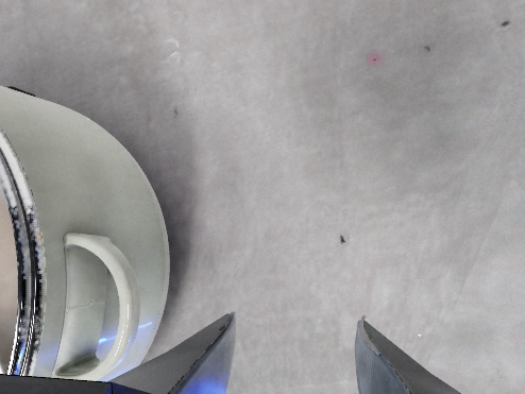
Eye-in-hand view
How far is the pale green pot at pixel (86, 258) beyond where the jaws currently end, along the gripper axis? Tell me briefly.
Approximately 5.8 centimeters.
How far do the fingertips need to slide left or right to match up with the spot at pixel (360, 41)? Tell me briefly.
Probably 4.4 centimeters to the right.
How far ahead of the fingertips is the spot at pixel (479, 336), measured along the gripper's pointing direction? Tell me briefly.
11.6 centimeters or so.
How far is the spot at pixel (316, 144) from where the fingertips are? Tell me briefly.
About 17.6 centimeters.
how far in front of the tool tip is the spot at pixel (360, 41), along the approach
Answer in a sentence.
The spot at pixel (360, 41) is 18.4 centimeters ahead.
